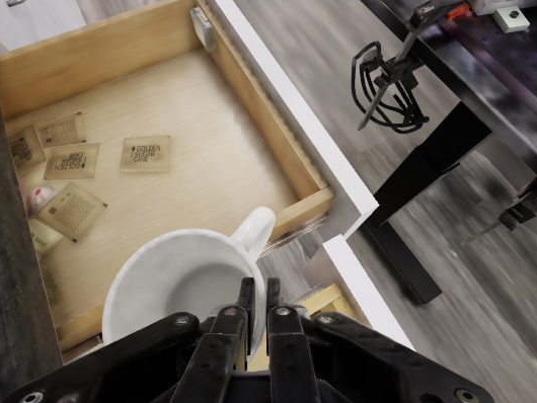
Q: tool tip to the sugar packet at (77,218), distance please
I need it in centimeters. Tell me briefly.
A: About 29.5 cm from the sugar packet at (77,218).
